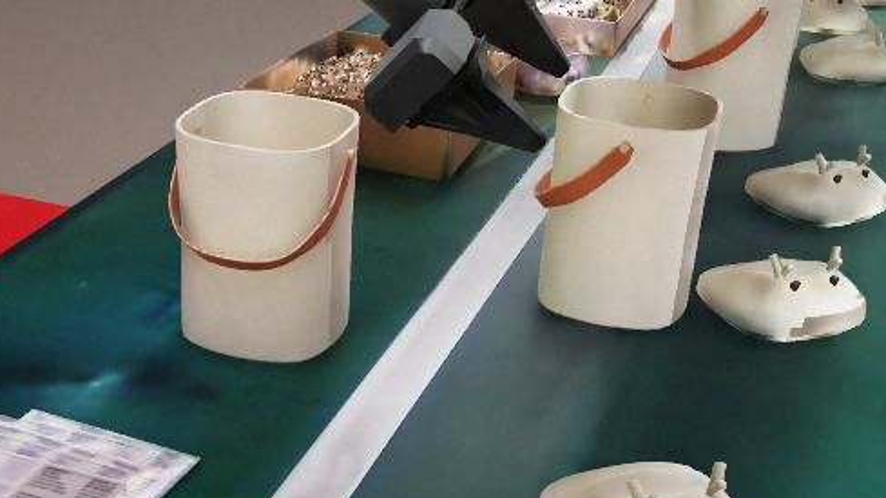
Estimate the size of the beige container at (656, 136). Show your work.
Real span ≈ 17.5 cm
Endpoints: (595, 323), (640, 79)
Span in the image = √((640 - 595)² + (323 - 79)²) = 248 px
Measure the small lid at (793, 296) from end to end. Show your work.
Real span ≈ 9.8 cm
Endpoints: (710, 306), (856, 289)
Span in the image = √((856 - 710)² + (306 - 289)²) = 147 px
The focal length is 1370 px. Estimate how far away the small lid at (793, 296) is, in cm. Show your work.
Distance = focal length × real span / span in the image = 1370 × 9.8 / 147 = 91.3 cm
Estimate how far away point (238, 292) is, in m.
0.85
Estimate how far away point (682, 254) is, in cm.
91.0
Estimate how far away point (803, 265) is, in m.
0.96
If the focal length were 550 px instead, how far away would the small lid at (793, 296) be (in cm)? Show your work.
Distance = focal length × real span / span in the image = 550 × 9.8 / 147 = 36.7 cm
